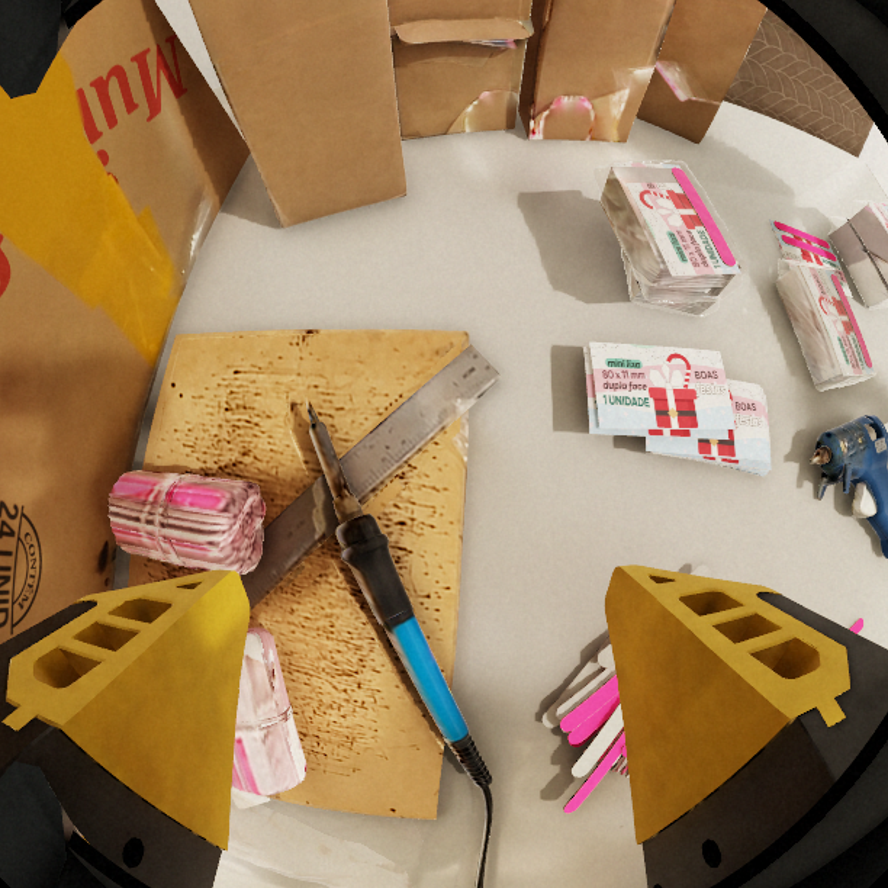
Up/down to aim the jaws at the bagged pack @ (663, 232) (camera frame):
Up.
Cam view up-or-down from the gripper's centerline for the blue soldering iron @ (386, 604):
Down.
wrist-cam end effector alignment to the spot at pixel (132, 224):
Left: 16 centimetres, up: 10 centimetres.
